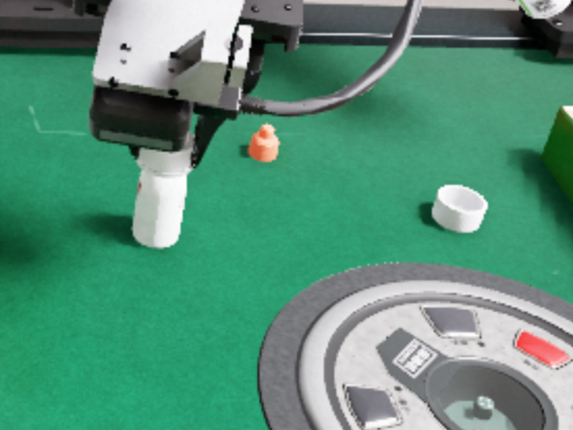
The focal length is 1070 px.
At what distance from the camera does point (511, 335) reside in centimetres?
60.7

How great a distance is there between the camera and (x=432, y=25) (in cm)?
91.8

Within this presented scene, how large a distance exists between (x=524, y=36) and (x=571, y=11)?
4.4 cm

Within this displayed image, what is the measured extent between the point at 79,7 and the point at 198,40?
0.254 feet

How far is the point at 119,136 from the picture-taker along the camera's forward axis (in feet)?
1.414

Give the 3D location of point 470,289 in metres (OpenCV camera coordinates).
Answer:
(0.103, 0.042, 0.629)

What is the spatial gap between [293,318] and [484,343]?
0.103m

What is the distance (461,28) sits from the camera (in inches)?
36.42

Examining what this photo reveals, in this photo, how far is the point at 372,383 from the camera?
1.810 feet

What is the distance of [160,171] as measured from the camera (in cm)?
53.3

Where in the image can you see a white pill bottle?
[547, 1]

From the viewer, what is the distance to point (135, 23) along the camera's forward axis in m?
0.432

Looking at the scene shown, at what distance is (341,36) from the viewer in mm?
875

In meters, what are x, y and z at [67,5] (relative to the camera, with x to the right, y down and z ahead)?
(-0.161, -0.155, 0.772)
